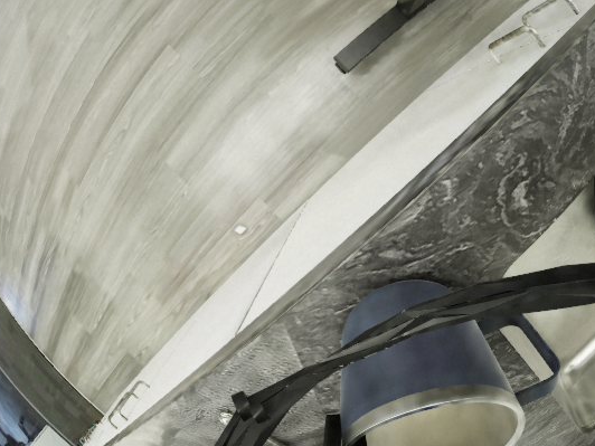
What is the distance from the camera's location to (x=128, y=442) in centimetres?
32.6

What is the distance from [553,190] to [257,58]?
1026mm

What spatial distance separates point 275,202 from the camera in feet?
3.613

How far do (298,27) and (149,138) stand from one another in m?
0.699

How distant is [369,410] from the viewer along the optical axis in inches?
4.19

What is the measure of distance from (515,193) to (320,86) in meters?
0.914

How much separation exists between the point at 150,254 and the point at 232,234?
0.421m

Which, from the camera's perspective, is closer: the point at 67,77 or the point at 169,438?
the point at 169,438

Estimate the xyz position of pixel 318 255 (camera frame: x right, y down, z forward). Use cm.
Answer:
(2.0, 3.2, 30.3)

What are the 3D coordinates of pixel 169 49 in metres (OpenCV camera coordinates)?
(-0.515, -0.651, 0.997)

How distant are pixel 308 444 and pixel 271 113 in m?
0.968

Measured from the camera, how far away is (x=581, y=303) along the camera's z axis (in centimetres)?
4.3

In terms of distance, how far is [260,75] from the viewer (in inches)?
38.63

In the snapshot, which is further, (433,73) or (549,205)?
(433,73)

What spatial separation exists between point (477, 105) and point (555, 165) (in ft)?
0.403

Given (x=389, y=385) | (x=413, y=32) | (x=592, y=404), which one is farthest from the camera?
(x=413, y=32)

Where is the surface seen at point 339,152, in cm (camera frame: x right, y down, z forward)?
(13.9, -23.8, 101.6)

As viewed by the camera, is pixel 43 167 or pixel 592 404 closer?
pixel 592 404

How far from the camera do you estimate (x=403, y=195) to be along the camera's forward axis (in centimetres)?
19.6

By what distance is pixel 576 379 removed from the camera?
0.311m

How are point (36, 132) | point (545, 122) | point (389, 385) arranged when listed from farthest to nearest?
point (36, 132), point (545, 122), point (389, 385)

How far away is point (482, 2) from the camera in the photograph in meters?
0.766

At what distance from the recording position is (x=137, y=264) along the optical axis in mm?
1287
